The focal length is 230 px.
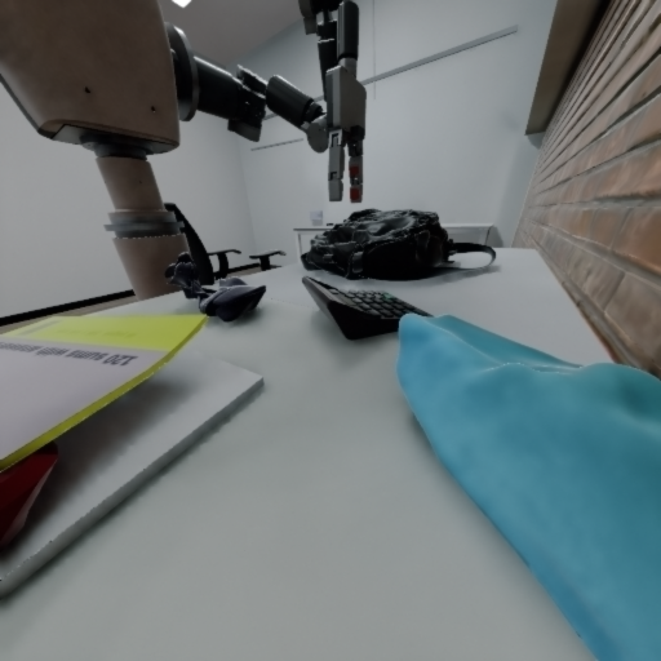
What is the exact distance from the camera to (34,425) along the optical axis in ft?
0.352

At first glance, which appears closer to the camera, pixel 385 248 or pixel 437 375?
pixel 437 375

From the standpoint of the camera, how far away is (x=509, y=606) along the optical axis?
79 millimetres

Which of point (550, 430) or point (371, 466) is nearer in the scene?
point (550, 430)

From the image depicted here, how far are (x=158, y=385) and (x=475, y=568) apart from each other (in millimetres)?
215

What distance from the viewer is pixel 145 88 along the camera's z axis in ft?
1.520

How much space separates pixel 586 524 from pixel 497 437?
0.094 ft

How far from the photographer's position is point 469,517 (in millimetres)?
102

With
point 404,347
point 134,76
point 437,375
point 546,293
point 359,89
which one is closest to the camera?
point 437,375

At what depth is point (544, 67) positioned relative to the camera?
105.9 cm

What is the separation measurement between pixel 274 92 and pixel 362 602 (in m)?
0.979

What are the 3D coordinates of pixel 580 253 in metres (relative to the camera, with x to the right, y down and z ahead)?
(0.418, -0.129, 0.387)

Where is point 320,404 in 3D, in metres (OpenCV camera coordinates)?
(-0.007, 0.053, 0.166)

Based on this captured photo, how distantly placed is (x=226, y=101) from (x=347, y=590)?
95.6cm

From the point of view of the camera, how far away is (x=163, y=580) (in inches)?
3.44

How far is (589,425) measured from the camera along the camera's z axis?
7.1 centimetres

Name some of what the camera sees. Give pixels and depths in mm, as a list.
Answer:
- black backpack [350,254]: 470 mm
- dark blue cloth [234,306]: 302 mm
- dark calculator [387,307]: 278 mm

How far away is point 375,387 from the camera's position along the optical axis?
18.0cm
